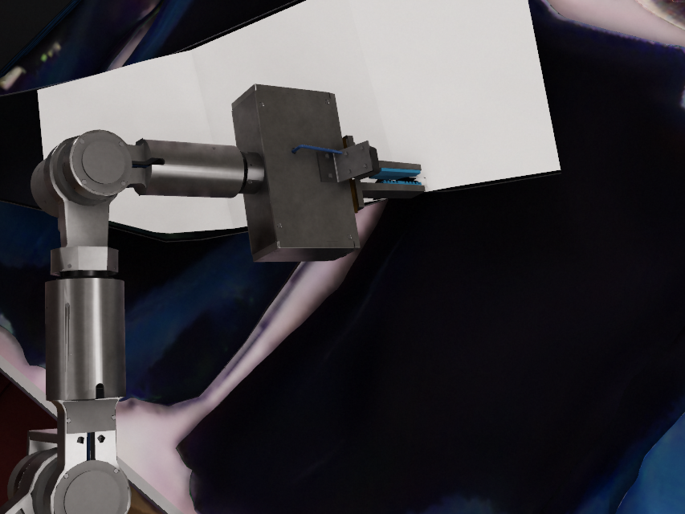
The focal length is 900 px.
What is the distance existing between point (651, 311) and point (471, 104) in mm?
283

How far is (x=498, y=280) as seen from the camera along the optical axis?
3.115ft

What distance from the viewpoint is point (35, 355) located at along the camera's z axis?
99.3cm

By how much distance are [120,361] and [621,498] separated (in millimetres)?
527

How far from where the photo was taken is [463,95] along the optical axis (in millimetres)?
890

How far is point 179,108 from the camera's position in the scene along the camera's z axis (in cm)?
94.4

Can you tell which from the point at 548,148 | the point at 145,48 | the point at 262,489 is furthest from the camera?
the point at 145,48

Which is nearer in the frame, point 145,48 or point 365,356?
point 365,356

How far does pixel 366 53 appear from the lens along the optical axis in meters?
0.902

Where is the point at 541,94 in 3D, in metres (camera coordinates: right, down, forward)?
(0.194, -0.158, 0.886)

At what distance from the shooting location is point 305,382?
0.946 m

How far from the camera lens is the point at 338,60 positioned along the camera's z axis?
909 millimetres

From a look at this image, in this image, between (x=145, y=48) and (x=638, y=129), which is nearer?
(x=638, y=129)

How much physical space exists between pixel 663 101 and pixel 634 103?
35 millimetres

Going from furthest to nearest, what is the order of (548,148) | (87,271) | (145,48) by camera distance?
1. (145,48)
2. (548,148)
3. (87,271)

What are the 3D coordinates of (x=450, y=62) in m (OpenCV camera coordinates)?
(0.106, -0.192, 0.896)

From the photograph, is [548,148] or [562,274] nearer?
[548,148]

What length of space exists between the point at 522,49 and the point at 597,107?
127mm

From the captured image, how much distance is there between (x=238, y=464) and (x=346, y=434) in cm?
11.7

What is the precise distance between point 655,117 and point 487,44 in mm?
210

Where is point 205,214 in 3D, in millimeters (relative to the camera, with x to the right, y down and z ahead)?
(-140, -44, 925)

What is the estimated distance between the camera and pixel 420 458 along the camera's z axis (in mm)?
929

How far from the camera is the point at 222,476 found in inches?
37.29
